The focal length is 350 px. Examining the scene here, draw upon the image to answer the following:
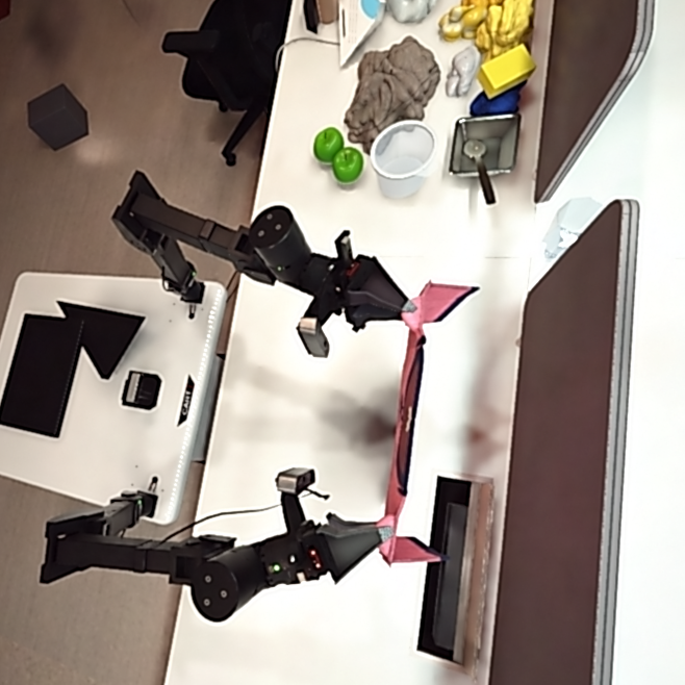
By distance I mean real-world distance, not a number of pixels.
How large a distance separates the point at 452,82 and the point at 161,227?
2.886 feet

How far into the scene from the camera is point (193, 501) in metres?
1.49

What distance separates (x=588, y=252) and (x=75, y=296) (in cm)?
129.6

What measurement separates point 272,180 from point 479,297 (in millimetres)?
655

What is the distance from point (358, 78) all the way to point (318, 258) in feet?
2.93

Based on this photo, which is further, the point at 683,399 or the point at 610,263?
the point at 683,399

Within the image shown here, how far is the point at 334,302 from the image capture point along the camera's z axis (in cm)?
46.4

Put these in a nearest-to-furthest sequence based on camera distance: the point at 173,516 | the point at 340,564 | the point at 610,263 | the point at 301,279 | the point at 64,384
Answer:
1. the point at 340,564
2. the point at 301,279
3. the point at 610,263
4. the point at 173,516
5. the point at 64,384

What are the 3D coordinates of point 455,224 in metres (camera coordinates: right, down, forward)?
(0.240, -0.259, 0.977)

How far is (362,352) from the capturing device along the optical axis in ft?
2.92

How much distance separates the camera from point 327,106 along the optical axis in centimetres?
113.4

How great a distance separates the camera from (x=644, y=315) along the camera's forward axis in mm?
870

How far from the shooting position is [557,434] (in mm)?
598

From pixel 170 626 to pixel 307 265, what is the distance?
6.037 feet

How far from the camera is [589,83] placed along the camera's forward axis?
776mm

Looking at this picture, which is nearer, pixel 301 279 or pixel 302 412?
pixel 301 279

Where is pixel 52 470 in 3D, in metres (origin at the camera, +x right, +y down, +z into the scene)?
(-0.889, 0.388, 0.840)

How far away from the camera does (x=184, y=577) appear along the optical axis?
36.7cm

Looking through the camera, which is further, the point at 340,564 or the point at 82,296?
the point at 82,296

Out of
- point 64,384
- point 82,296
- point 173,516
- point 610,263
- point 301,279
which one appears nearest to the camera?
point 301,279

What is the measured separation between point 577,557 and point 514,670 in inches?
10.84

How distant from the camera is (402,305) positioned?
447 millimetres

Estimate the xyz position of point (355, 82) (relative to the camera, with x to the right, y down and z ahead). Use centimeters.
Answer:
(-0.4, -69.6, 114.7)
